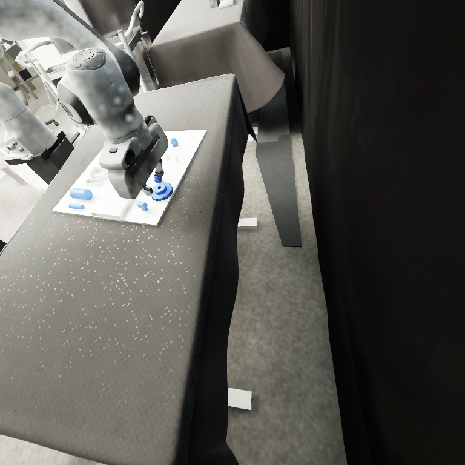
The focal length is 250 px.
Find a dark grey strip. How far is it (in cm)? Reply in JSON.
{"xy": [272, 114], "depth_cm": 213.1}
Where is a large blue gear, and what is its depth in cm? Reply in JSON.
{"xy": [165, 189], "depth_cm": 65.1}
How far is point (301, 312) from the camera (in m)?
1.158
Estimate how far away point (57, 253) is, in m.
0.649
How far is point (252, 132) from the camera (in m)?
1.194
